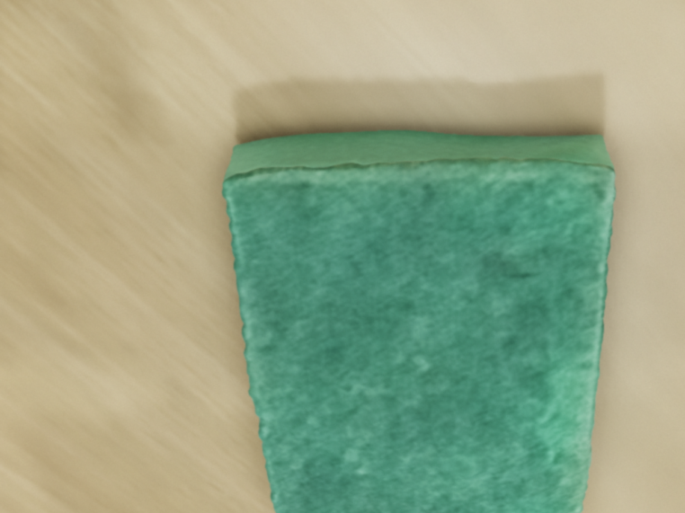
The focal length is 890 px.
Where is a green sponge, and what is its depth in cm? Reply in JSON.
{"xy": [408, 292], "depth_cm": 14.8}
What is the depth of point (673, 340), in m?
0.173
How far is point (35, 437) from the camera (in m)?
0.185
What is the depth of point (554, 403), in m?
0.157
